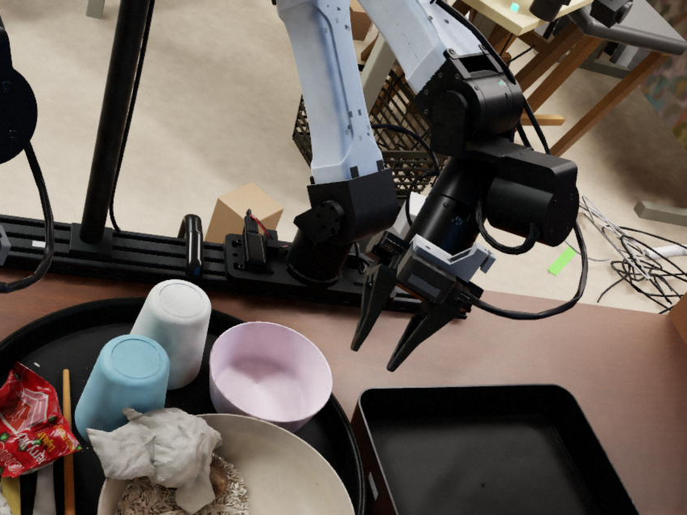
The white crumpled tissue near x=180, y=461 lies at roughly 66 cm from the camera.
The spot at pixel x=535, y=421 is at a depth of 93 cm.
The scene depth at the pink bowl near x=291, y=374 is 84 cm.
From the viewpoint of this photo, the red snack wrapper near x=18, y=405 is 70 cm away.
From the viewpoint of this photo, the spot at pixel x=494, y=503 is 82 cm away.
Measured from the camera, the closer of the spot at pixel x=354, y=125 and the brown wooden chopstick near x=71, y=503 is the brown wooden chopstick near x=71, y=503.
